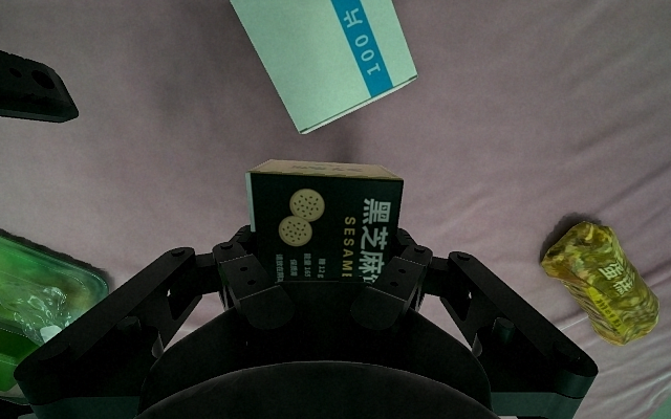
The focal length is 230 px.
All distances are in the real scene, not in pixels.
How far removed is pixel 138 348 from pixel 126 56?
0.243 m

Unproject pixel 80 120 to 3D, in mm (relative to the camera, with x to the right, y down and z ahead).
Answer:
(-230, -80, 208)

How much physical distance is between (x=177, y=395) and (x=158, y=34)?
0.264 m

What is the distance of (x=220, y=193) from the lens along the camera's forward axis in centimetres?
23.3

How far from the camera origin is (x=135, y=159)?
22.0cm

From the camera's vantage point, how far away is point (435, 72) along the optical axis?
0.206m

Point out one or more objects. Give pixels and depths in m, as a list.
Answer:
- yellow gold snack package (597, 291): 0.252 m

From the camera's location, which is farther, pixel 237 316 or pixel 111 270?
pixel 111 270

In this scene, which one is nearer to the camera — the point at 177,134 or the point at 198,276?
the point at 198,276

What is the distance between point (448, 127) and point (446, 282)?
17.2cm

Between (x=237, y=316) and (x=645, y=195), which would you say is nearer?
(x=237, y=316)

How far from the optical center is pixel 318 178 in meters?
0.117

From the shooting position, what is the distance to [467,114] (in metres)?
0.218

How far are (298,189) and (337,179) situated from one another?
2.0cm

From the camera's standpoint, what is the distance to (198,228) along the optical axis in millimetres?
244

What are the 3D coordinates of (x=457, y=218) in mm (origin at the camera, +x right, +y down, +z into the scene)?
(133, 10, 251)

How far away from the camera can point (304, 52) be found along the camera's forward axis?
6.14 inches

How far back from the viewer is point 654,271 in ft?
0.915
